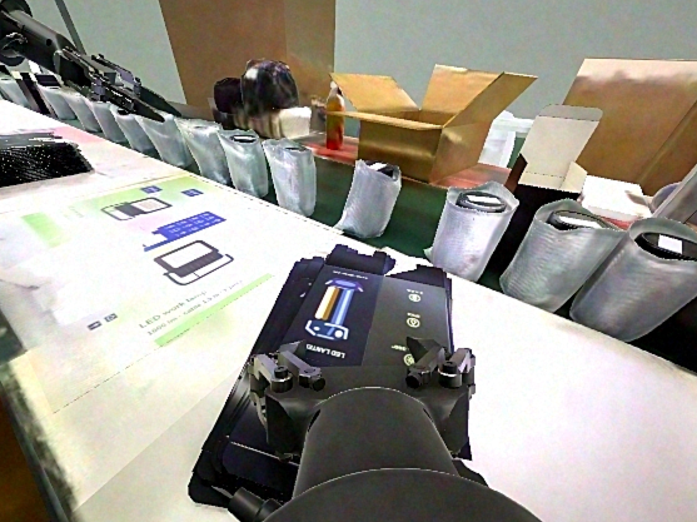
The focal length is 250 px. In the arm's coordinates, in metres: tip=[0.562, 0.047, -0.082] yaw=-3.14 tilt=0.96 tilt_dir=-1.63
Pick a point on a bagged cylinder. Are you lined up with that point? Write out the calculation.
Bagged cylinder: pixel (289, 157)
Where the gripper would land if it went straight down: (355, 342)
Gap right in the picture ≈ -0.108 m
Gap up in the picture ≈ 0.354 m
Picture right, in the arm's axes = (cos(yaw), sin(yaw)) = (cos(-3.14), sin(-3.14)) = (-1.000, -0.002)
Picture up, in the arm's axes = (-sin(yaw), cos(yaw)) = (0.002, -1.000)
Move = gap right × picture right + gap up × picture up = -0.108 × (-1.000, -0.002) + 0.354 × (0.002, -1.000) = (0.109, -0.354) m
New position = tip + move = (0.562, 0.047) + (0.109, -0.354) = (0.671, -0.307) m
Length of the move = √(0.109² + (-0.354)²) = 0.370 m
Lined up (within 0.02 m)? 0.370 ≥ 0.02, so no
